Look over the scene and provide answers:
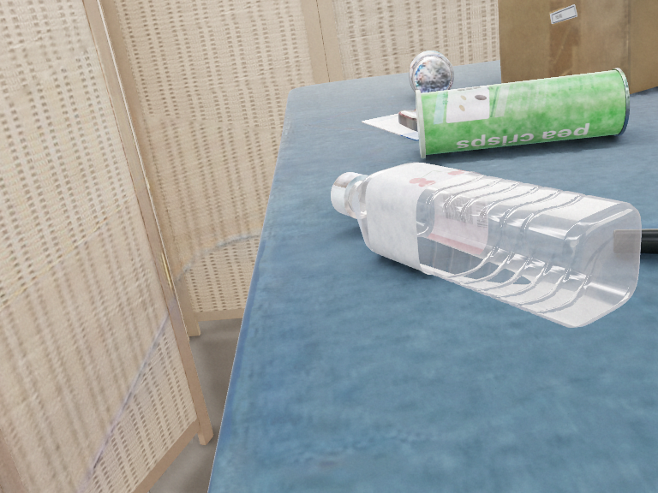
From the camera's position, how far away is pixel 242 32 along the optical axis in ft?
5.325

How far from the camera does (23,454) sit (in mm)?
1005

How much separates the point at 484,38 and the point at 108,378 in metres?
1.254

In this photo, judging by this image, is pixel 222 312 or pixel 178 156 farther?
pixel 222 312

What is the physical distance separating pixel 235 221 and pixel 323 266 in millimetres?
1418

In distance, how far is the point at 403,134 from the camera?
779mm

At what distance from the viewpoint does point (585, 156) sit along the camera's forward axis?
608 millimetres

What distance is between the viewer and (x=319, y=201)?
58.0 centimetres

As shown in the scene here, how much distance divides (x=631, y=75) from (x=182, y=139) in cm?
121.8

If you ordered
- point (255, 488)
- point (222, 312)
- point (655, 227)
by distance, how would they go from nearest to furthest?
point (255, 488)
point (655, 227)
point (222, 312)

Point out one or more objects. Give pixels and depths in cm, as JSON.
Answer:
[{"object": "clear plastic bottle", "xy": [521, 240], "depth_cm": 32.2}, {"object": "green chips can", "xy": [571, 106], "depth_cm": 62.0}]

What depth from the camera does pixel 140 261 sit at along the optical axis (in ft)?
4.127

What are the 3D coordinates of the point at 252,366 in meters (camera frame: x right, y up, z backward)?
(-0.040, -0.063, -0.332)

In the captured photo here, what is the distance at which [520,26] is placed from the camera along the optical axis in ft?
3.111

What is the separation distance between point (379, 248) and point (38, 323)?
0.790 meters

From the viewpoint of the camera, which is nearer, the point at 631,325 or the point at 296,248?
the point at 631,325

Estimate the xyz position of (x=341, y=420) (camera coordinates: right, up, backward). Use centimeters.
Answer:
(0.5, -7.7, -28.1)

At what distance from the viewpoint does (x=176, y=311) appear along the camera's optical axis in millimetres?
1369
